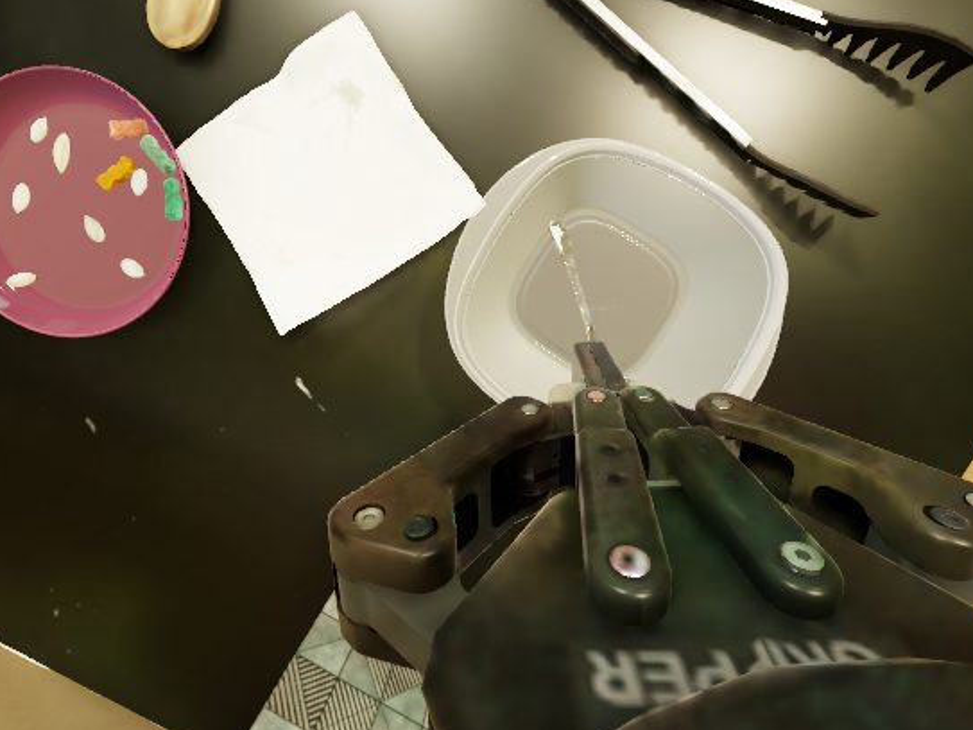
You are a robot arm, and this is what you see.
> In this image, how far are the gripper's fingertips from the white napkin at x=344, y=187?
(1) 0.246 metres (2) 0.473 metres (3) 0.067 metres (4) 0.128 metres
(1) 0.246 metres
> Under 0.13 metres from my fingertips to the point at x=534, y=128?
(1) Yes (2) No
(2) No
